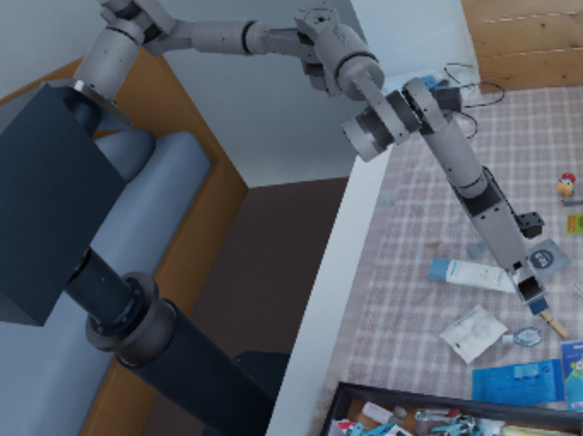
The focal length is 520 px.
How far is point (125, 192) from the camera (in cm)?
199.4
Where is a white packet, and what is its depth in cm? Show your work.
Location: (472, 342)
Edges: (454, 348), (492, 316)
Apparent size = sqrt((492 - 454)^2 + (348 - 316)^2) = 50 px
True size: about 7.5 cm
Depth = focal length * true size / apparent size = 520 * 7.5 / 50 = 78.0 cm
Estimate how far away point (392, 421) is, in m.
0.698
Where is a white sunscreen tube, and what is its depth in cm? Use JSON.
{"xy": [501, 281], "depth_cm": 80.4}
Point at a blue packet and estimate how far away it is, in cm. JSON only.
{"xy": [582, 356], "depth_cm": 67.4}
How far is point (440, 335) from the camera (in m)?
0.780
